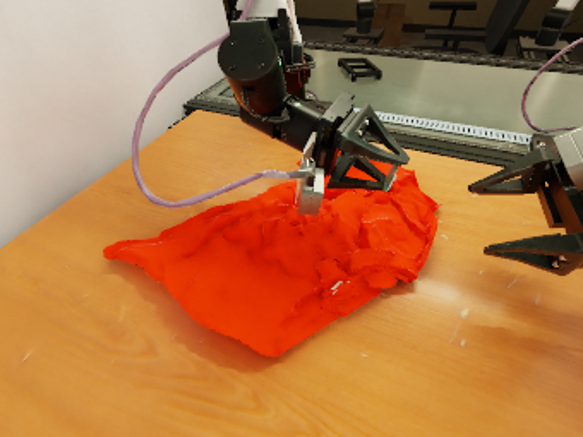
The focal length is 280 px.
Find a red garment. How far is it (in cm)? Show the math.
Pixel: (222, 252)
Endpoints: (181, 304), (435, 212)
Apparent size = √((435 - 181)² + (304 - 212)²) = 270 px
True size ≈ 36.9 cm
Distance = focal length × true size / apparent size = 280 × 36.9 / 270 = 38.3 cm
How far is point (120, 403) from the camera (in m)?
0.298
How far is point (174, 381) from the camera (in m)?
0.310
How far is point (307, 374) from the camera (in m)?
0.309
